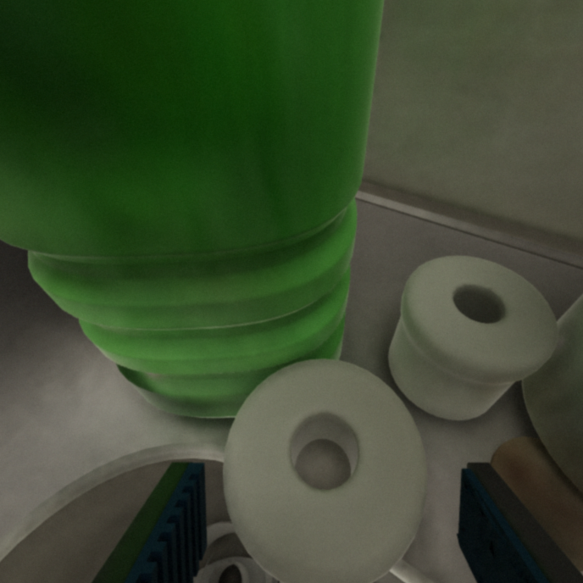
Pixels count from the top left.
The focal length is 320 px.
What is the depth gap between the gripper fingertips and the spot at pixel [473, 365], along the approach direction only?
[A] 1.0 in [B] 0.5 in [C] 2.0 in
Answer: [A] 1.0 in
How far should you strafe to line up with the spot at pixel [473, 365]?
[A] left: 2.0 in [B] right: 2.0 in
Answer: [B] right: 2.0 in
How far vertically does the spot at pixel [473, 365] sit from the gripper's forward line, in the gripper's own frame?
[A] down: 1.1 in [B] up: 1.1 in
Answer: [B] up: 1.1 in
